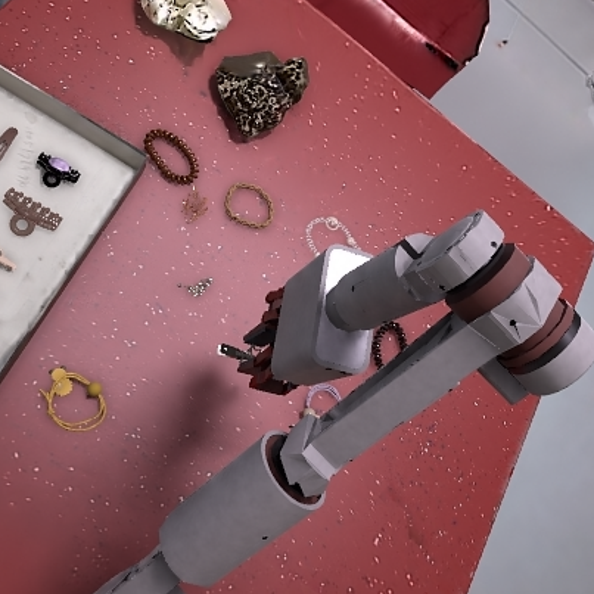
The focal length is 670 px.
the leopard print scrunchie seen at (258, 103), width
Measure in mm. 104
